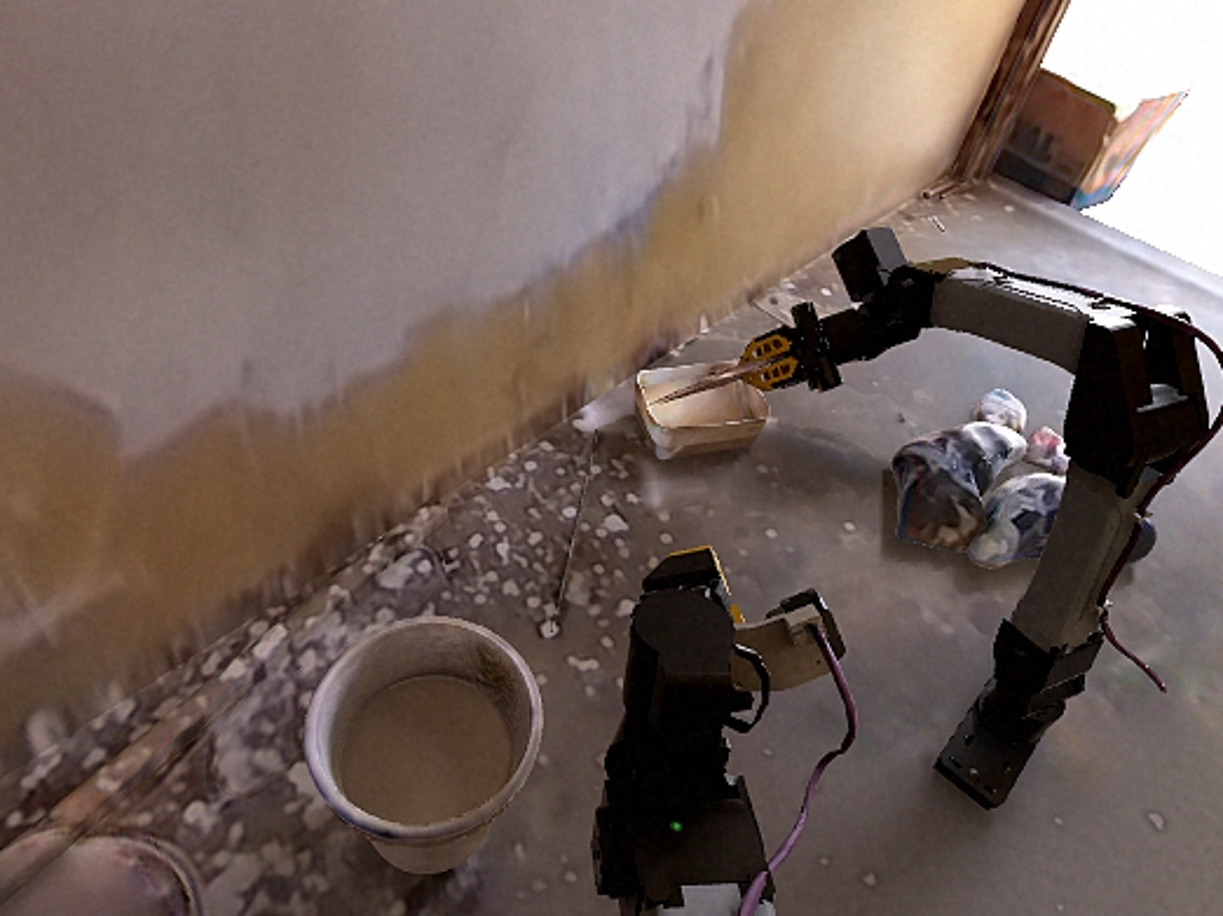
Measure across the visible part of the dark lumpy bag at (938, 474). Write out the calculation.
Real size ≈ 13.0 cm
Edge pixels: (897, 450), (981, 499)
Apparent size = √((981 − 897)² + (499 − 450)²) = 97 px
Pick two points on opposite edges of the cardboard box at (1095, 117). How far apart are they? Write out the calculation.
Real size ≈ 35.0 cm
Edge pixels: (1055, 201), (1124, 60)
Apparent size = √((1124 − 1055)² + (201 − 60)²) = 157 px
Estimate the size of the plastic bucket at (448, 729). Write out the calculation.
Real size ≈ 18.2 cm
Edge pixels: (351, 827), (494, 634)
Apparent size = √((494 − 351)² + (827 − 634)²) = 240 px
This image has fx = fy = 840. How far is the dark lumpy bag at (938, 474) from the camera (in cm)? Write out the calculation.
Depth = focal length × real size / apparent size = 840 × 13.0 / 97 = 112.6 cm
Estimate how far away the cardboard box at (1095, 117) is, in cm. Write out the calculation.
Depth = focal length × real size / apparent size = 840 × 35.0 / 157 = 187.3 cm
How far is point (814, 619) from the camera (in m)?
0.516
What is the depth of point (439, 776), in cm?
70.2
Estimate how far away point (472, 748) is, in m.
0.722
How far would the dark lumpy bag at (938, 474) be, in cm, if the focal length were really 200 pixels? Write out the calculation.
Depth = focal length × real size / apparent size = 200 × 13.0 / 97 = 26.8 cm
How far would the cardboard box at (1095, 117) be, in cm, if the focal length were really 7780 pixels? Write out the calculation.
Depth = focal length × real size / apparent size = 7780 × 35.0 / 157 = 1734.4 cm
